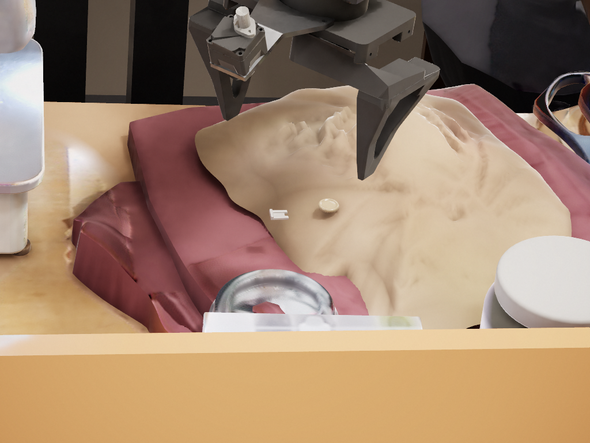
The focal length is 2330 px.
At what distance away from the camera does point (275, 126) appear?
5.411ft

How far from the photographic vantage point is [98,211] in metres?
1.619

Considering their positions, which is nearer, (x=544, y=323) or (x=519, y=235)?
(x=544, y=323)

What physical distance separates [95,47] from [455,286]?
1.721 meters

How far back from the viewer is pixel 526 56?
6.997ft

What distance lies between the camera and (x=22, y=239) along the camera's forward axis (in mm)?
1586

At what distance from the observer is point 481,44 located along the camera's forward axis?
2148 mm

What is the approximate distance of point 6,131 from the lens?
1.588 m

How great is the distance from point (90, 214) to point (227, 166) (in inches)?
4.08

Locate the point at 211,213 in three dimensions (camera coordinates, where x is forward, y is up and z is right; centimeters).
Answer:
(161.5, 0.5, -5.8)

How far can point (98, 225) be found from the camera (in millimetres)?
1591

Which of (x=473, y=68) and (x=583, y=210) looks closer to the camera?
(x=583, y=210)

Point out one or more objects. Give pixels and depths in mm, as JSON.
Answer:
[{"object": "maroon cloth", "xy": [118, 217], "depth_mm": 1611}]

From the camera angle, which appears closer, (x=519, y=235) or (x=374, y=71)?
(x=374, y=71)

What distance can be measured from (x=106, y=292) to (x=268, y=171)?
14.7 centimetres

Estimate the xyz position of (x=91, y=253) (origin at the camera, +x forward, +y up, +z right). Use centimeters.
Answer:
(157.4, -2.2, -13.7)

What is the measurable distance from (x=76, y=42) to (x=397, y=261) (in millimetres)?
745

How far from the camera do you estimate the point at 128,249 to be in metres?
1.573
